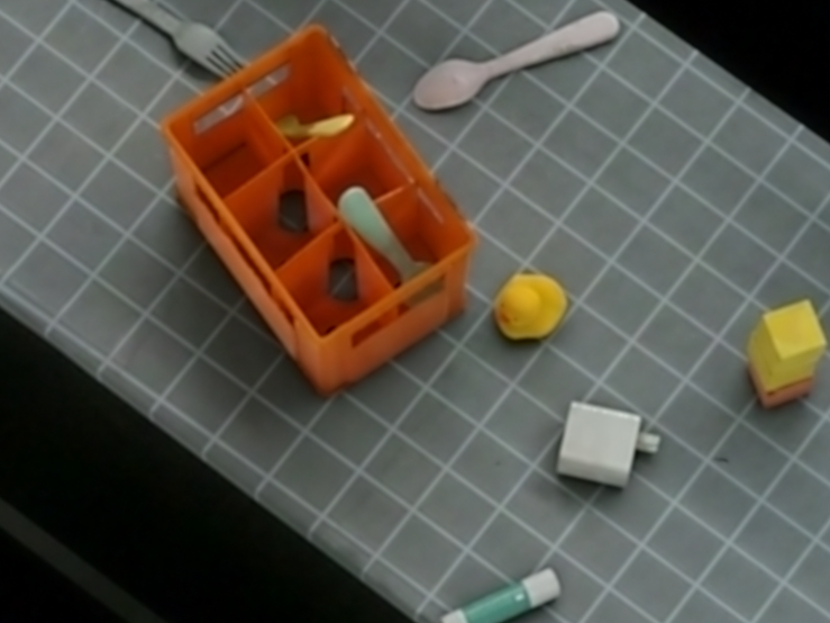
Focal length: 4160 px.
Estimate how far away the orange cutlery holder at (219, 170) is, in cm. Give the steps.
Physical span ≈ 22.6 cm
Opposite edges: (228, 78), (417, 340)
Span in pixels = sqrt((417 - 228)^2 + (340 - 78)^2) = 323 px
Depth = focal length * physical span / span in pixels = 4160 * 22.6 / 323 = 291.1 cm
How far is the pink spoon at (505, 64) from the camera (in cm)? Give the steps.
Physical span ≈ 15.8 cm
Opposite edges: (413, 95), (618, 27)
Span in pixels = sqrt((618 - 413)^2 + (95 - 27)^2) = 216 px
Depth = focal length * physical span / span in pixels = 4160 * 15.8 / 216 = 304.3 cm
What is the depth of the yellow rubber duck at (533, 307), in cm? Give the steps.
Physical span ≈ 5.0 cm
Opposite edges: (495, 307), (565, 307)
Span in pixels = 565 - 495 = 70 px
Depth = focal length * physical span / span in pixels = 4160 * 5.0 / 70 = 297.1 cm
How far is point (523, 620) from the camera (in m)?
2.899
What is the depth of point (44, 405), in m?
3.749
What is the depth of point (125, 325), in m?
2.949
